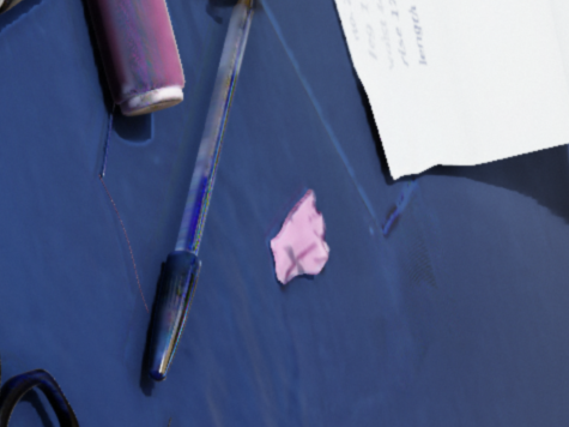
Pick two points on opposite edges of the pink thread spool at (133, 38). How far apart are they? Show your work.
True span: about 2.3 cm
Opposite edges: (99, 47), (172, 29)
Span in the image = sqrt((172 - 99)^2 + (47 - 29)^2) = 75 px
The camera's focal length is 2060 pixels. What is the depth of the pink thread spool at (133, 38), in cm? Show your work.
Distance from the camera = focal length * true span / span in the image = 2060 * 2.3 / 75 = 63.2 cm
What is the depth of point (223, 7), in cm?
69.3
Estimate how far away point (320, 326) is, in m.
0.712
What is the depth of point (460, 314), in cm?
80.3
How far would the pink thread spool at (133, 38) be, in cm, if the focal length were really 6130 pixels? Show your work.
Distance from the camera = focal length * true span / span in the image = 6130 * 2.3 / 75 = 188.0 cm
